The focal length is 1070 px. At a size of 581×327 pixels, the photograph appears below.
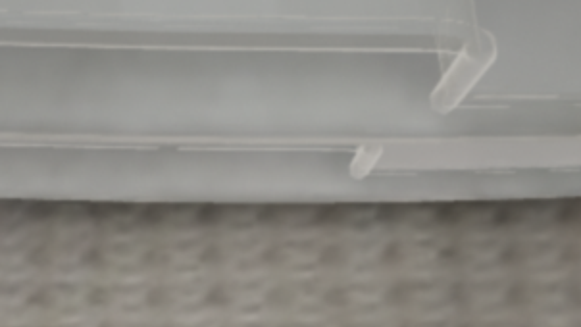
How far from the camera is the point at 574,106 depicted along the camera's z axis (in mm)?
148

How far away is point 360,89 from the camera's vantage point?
0.144 m

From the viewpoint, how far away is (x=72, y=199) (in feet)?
0.655

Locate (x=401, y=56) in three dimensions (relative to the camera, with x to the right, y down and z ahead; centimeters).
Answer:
(1.5, -1.4, 14.6)

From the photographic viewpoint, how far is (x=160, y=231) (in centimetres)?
20.6

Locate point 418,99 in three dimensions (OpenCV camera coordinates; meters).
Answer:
(0.017, -0.009, 0.145)

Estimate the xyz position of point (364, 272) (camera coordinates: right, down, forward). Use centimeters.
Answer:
(1.4, 2.1, 20.9)

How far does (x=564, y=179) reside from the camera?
210mm

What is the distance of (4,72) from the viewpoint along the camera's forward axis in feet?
0.456

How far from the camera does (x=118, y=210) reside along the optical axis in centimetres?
20.6

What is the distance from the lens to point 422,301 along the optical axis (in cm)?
20.9

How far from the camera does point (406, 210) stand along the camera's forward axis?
0.212 metres
